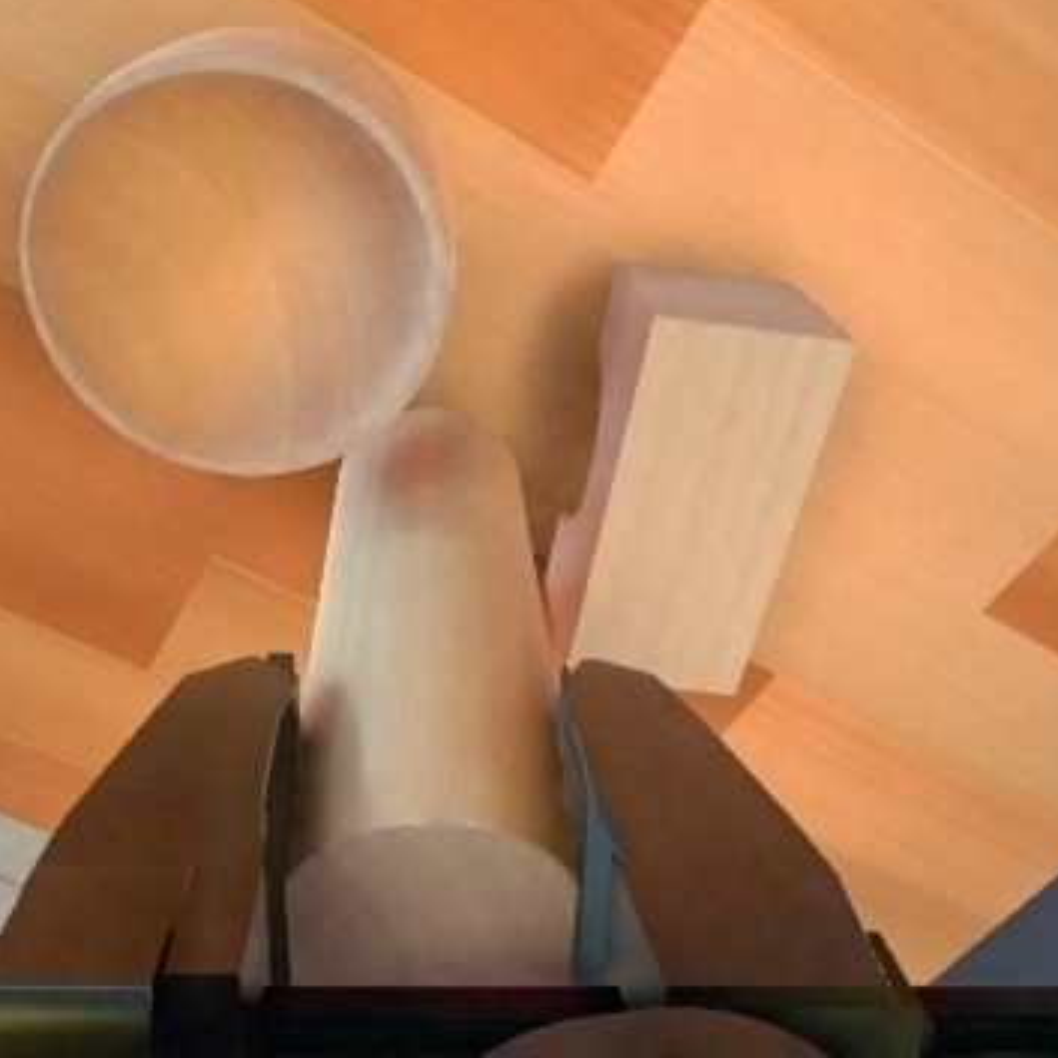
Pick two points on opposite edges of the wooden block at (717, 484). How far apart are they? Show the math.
Actual span ≈ 3.1 cm
Edges: (593, 456), (802, 504)
Span in pixels = √((802 − 593)² + (504 − 456)²) = 214 px
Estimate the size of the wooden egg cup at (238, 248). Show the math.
Actual span ≈ 4.8 cm
Edges: (238, 26), (238, 473)
Span in pixels = 473 − 26 = 447 px
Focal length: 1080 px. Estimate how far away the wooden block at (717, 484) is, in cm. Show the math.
Distance = focal length × actual span ÷ span in pixels = 1080 × 3.1 ÷ 214 = 15.6 cm
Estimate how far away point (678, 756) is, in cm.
9.4
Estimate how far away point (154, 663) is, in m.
0.210
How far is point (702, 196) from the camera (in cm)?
16.7
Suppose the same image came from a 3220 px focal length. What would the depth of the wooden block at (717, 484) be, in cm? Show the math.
Distance = focal length × actual span ÷ span in pixels = 3220 × 3.1 ÷ 214 = 46.6 cm
